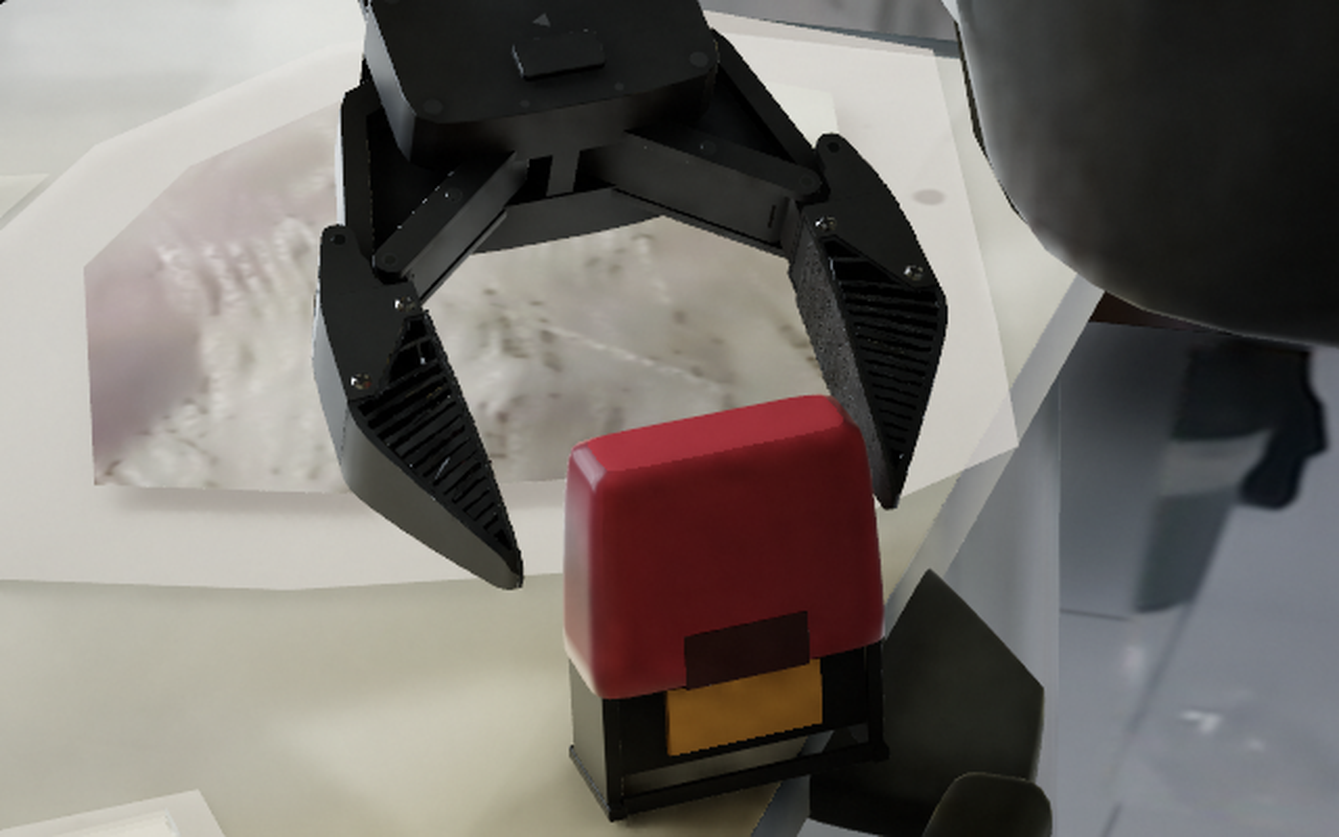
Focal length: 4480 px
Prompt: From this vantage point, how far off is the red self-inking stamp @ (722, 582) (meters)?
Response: 1.018m

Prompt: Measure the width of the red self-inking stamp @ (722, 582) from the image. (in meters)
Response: 0.074m

